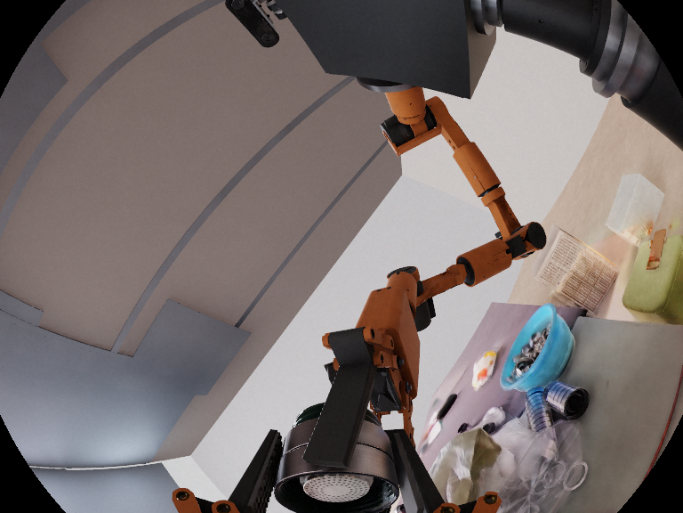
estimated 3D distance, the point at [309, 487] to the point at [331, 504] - 36 millimetres
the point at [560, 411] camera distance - 340 millimetres
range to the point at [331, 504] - 112 millimetres
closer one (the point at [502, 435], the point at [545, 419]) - the point at [545, 419]
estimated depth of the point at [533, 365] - 496 millimetres
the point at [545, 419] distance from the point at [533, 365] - 154 millimetres
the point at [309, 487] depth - 101 millimetres
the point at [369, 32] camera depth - 254 millimetres
